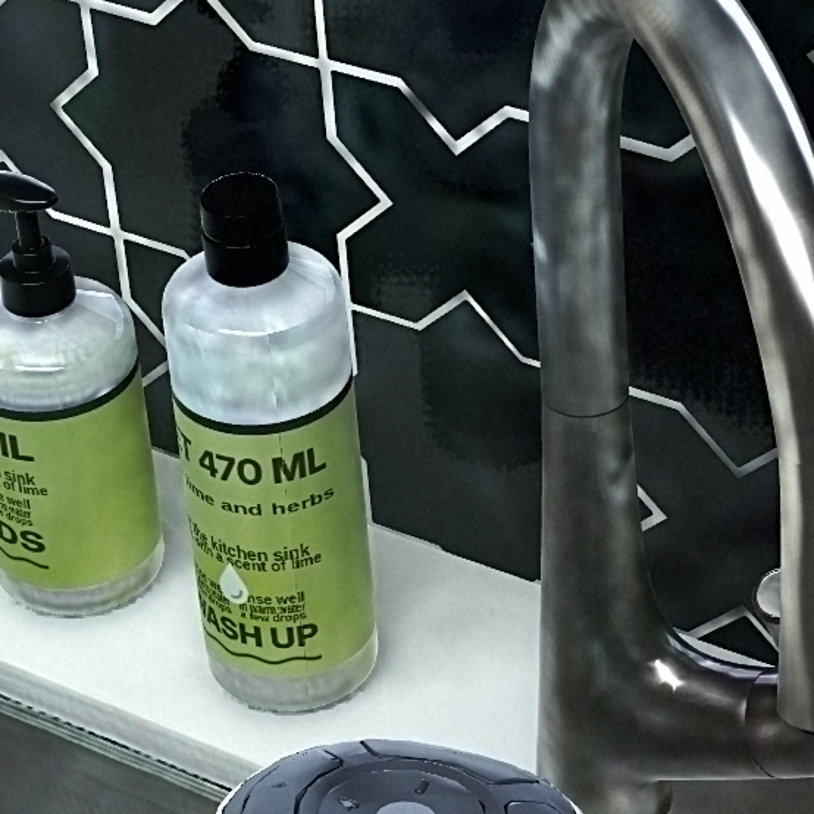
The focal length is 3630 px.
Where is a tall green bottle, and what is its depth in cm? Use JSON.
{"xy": [310, 631], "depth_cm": 130.4}
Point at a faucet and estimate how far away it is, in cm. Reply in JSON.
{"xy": [679, 703], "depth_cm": 120.0}
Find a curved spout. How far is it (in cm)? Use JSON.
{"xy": [751, 122], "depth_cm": 93.6}
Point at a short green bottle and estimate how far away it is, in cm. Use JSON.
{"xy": [99, 478], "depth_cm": 135.4}
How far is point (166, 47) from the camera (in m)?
1.341
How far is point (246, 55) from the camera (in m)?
1.317
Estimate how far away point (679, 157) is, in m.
1.212
